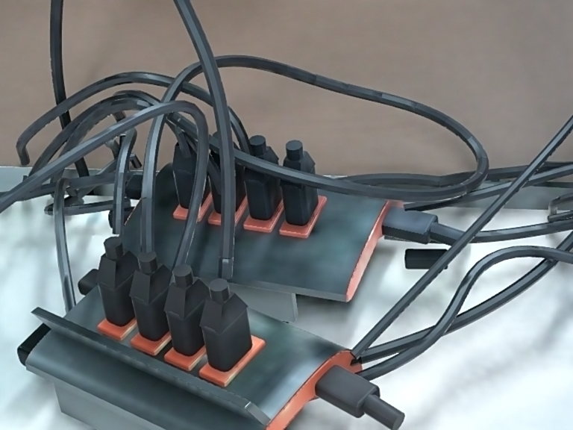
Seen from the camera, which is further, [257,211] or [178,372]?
[257,211]

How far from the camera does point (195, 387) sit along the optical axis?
0.513 metres

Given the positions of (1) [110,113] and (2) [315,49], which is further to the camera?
(2) [315,49]

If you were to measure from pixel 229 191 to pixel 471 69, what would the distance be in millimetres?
235

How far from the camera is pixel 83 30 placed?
779mm

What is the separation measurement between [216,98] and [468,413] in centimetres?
15.0

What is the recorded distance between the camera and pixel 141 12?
2.583 ft

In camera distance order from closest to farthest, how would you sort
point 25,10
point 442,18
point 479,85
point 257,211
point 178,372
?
point 178,372
point 257,211
point 479,85
point 442,18
point 25,10

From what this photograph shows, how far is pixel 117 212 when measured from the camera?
0.542m

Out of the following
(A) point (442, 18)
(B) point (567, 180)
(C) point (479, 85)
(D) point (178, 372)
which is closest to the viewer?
(D) point (178, 372)

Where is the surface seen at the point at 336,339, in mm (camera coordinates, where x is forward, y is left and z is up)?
(598, -19, -48)

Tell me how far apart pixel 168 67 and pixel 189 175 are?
15.6cm

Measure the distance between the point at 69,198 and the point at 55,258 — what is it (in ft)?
0.099

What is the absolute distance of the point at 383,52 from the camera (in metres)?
0.735

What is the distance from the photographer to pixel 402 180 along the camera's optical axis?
0.650m

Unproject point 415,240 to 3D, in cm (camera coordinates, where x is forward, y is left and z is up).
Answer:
(59.9, -4.9, -1.0)

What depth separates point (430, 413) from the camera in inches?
22.14

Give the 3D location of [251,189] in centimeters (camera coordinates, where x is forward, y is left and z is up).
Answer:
(59.2, 1.3, 0.9)

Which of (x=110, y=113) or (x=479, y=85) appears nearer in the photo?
(x=110, y=113)

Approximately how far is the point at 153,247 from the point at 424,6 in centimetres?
27.8

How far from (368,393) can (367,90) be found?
17.2 cm

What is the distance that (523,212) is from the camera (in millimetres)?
645

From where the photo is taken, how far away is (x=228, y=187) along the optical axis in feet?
1.685
